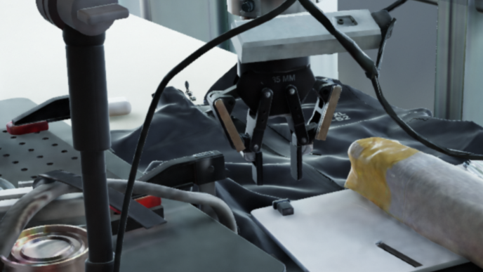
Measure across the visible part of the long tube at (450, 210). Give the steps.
Real size ~ 7.9 cm
Edges: (433, 242), (471, 173)
Size in pixels = sqrt((471 - 433)**2 + (242 - 173)**2) = 79 px
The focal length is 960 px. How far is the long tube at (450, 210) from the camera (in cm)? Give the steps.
Depth = focal length * real size / size in pixels = 960 * 7.9 / 79 = 96.0 cm
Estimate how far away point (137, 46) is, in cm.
184.5
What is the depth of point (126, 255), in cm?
75.8
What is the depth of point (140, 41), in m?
1.888
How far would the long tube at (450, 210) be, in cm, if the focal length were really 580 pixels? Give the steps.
Depth = focal length * real size / size in pixels = 580 * 7.9 / 79 = 58.0 cm
